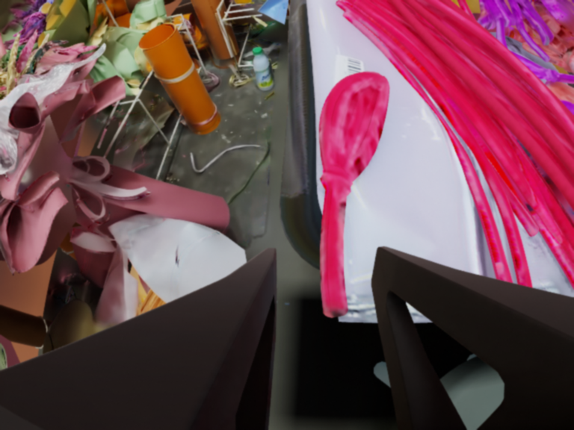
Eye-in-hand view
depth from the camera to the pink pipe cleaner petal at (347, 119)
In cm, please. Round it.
13 cm
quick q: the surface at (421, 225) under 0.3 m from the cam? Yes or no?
yes
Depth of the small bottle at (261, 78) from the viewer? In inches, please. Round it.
34 in
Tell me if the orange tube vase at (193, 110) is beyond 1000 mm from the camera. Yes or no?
no
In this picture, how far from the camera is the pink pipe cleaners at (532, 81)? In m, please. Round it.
0.12 m
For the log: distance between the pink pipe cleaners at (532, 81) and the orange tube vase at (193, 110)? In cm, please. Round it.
79 cm
